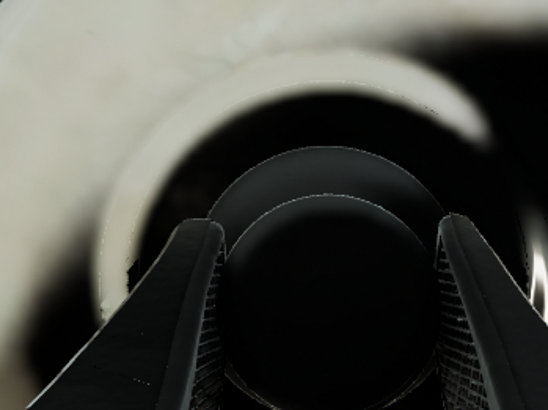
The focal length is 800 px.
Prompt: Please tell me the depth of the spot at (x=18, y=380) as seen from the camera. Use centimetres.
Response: 16.7 centimetres

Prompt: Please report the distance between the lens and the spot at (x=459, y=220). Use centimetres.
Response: 13.3 centimetres

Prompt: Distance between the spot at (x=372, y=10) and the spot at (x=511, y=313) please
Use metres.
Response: 0.073 metres

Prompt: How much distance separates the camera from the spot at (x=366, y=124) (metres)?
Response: 0.156 metres

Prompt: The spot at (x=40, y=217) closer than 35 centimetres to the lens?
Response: yes

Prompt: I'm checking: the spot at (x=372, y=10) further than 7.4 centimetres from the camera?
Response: yes

